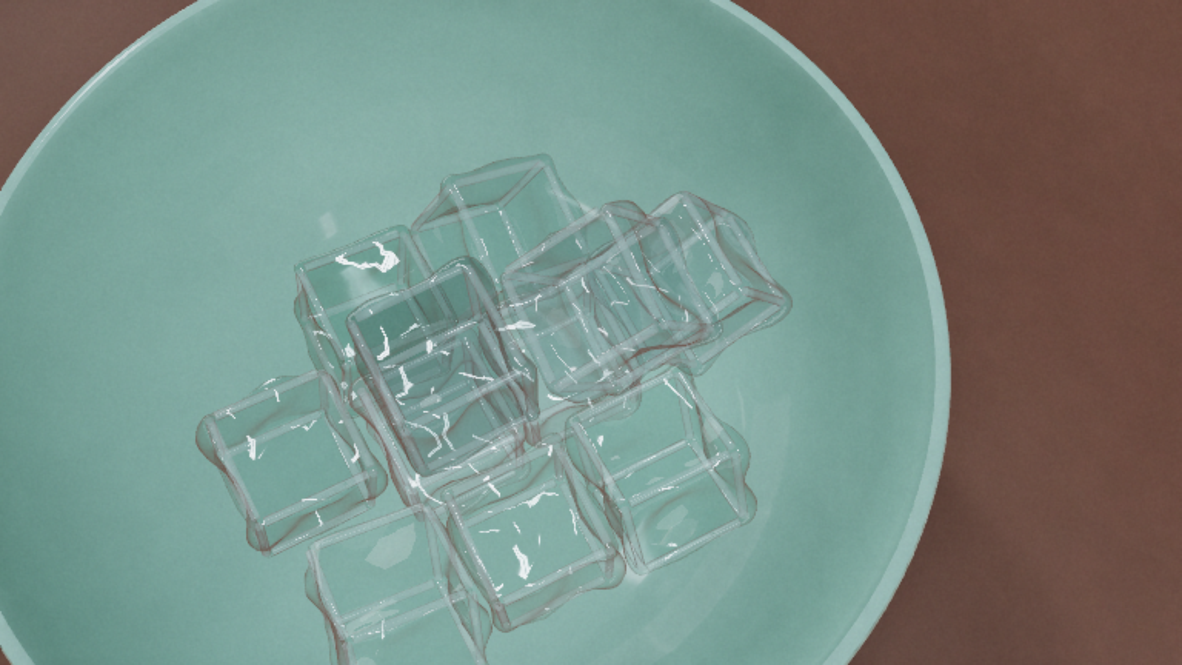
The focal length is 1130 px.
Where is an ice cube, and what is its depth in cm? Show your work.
Pixel: (460, 337)
Endpoints: (407, 289), (485, 446)
Size in pixels = √((485 − 407)² + (446 − 289)²) = 175 px
True size ≈ 2.7 cm
Distance = focal length × true size ÷ size in pixels = 1130 × 2.7 ÷ 175 = 17.4 cm
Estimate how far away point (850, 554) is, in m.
0.16
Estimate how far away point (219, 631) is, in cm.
17.5
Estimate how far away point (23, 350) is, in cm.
16.5
